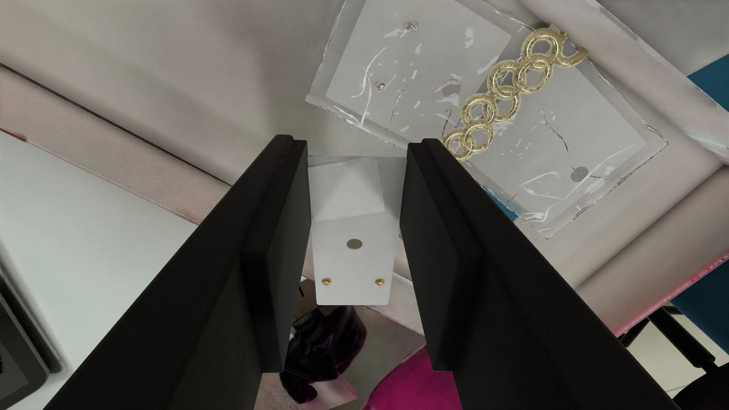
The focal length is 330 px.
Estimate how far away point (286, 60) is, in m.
0.12
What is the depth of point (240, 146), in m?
0.14
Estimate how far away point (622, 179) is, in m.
0.13
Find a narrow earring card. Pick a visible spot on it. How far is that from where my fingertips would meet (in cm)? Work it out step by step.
Where the fingertips would meet: at (356, 184), depth ~ 7.8 cm
Narrow earring card: at (343, 252), depth ~ 9.1 cm
Forward = object depth - fingertip depth = 9.1 - 7.8 = 1.3 cm
Right of the fingertips ~ -0.4 cm
Down from the fingertips ~ 1.8 cm
Straight-line distance = sqrt(forward**2 + right**2 + down**2) = sqrt(1.3**2 + (-0.4)**2 + 1.8**2) = 2.3 cm
